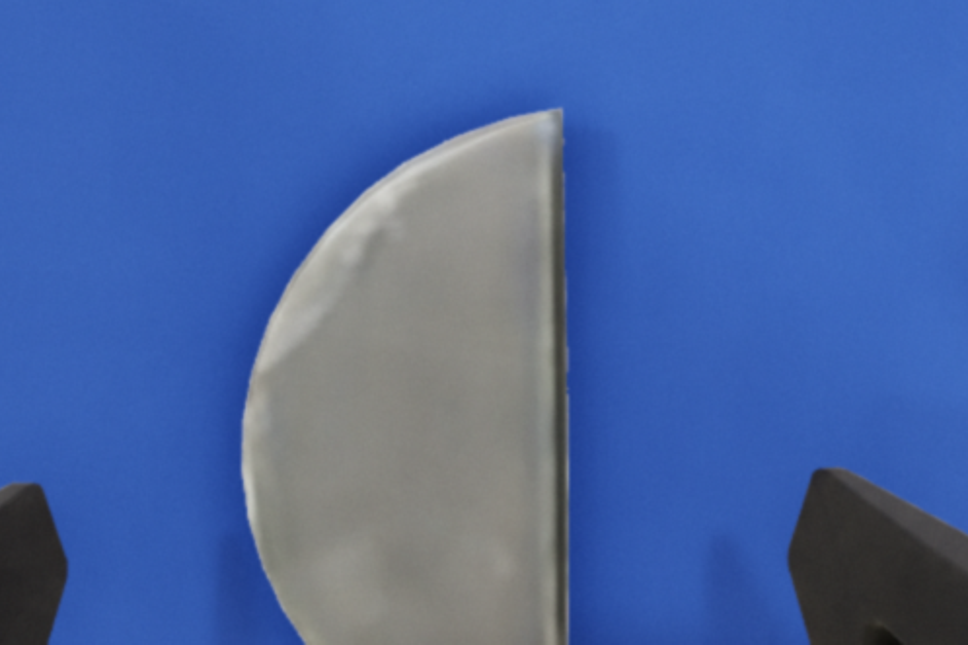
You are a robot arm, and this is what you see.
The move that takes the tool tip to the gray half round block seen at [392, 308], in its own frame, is 0.2 inches to the left, 0.2 inches up and 1.4 inches forward.
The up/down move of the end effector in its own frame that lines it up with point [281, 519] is 0.9 inches down.
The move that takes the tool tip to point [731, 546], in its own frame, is 2.2 inches to the right, 1.8 inches down and 1.5 inches forward.
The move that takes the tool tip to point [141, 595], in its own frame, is 2.0 inches to the left, 2.0 inches down and 1.2 inches forward.
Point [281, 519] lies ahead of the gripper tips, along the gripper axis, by 0.9 inches.
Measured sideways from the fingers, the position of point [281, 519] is 0.9 inches to the left.
